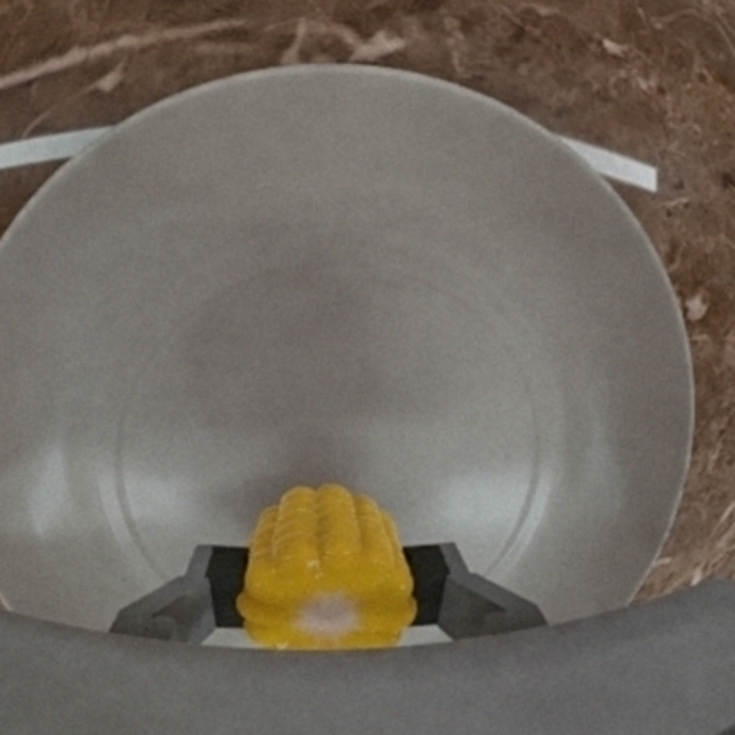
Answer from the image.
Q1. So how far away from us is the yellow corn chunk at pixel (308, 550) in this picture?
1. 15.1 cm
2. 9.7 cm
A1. 2

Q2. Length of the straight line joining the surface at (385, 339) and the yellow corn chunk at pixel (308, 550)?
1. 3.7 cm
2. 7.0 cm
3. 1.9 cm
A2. 2

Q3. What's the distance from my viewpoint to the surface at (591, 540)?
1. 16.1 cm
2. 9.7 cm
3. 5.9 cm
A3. 1

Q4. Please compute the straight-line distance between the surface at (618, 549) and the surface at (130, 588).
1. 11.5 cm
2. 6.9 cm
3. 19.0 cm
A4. 3

